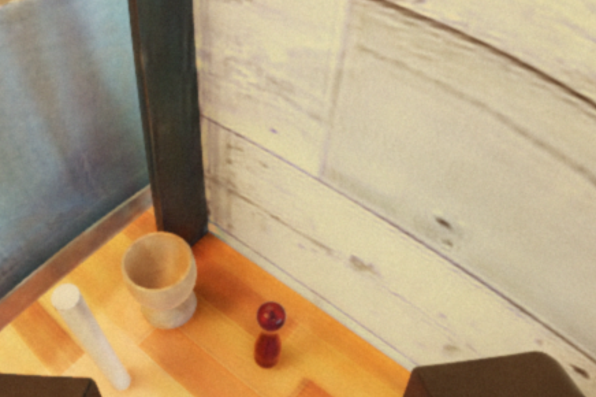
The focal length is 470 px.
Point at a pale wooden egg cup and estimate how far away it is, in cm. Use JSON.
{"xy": [153, 278], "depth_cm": 32.2}
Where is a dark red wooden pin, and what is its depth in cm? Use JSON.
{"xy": [276, 314], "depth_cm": 25.6}
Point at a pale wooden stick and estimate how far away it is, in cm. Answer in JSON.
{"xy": [95, 337], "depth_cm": 23.6}
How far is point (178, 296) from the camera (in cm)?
29.0
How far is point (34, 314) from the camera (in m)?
0.333
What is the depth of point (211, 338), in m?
0.324
